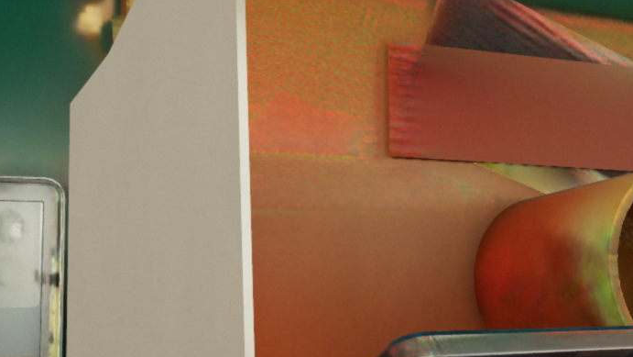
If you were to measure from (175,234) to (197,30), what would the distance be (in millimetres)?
41

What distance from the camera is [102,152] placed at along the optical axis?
0.252 meters

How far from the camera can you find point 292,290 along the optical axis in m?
0.364

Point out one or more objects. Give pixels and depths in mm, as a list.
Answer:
- flat strip (621,134): 451 mm
- dark striped sheet (459,24): 423 mm

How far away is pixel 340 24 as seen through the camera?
39.7cm

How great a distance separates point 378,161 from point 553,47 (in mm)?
132

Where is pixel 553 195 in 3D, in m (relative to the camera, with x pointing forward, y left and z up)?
(0.386, -0.115, -0.008)

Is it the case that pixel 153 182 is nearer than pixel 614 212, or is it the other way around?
pixel 153 182

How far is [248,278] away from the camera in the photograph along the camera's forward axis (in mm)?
118

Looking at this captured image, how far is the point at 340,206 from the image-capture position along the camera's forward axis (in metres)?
0.380

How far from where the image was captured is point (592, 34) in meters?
0.459

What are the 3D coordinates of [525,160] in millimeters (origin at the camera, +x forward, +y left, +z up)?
(422, -111, 10)

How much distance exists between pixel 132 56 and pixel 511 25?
0.922ft

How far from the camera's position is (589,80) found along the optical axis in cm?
44.9

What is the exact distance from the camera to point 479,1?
431 millimetres

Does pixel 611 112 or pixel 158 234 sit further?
pixel 611 112

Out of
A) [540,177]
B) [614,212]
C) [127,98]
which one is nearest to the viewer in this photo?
[127,98]

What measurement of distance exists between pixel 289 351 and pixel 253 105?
0.378 feet
